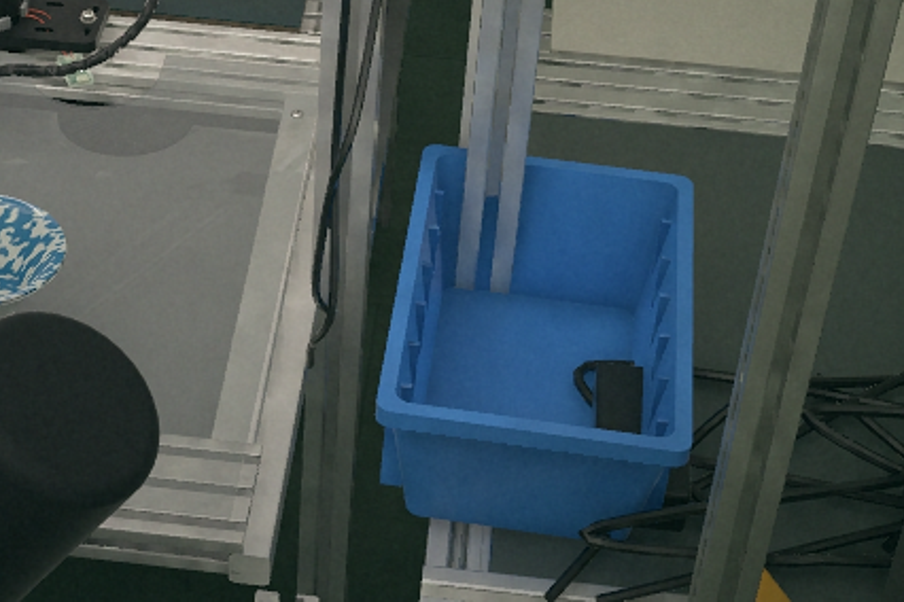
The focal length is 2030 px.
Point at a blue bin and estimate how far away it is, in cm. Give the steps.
Position in the image: (508, 458)
Edges: (390, 327), (691, 365)
Size in the image = √((691 − 390)² + (365 − 327)²) = 303 px
True size ≈ 18.5 cm
Distance = focal length × true size ÷ size in the image = 2030 × 18.5 ÷ 303 = 123.9 cm
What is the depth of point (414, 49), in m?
3.108
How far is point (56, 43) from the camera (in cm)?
166.1
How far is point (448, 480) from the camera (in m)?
1.240
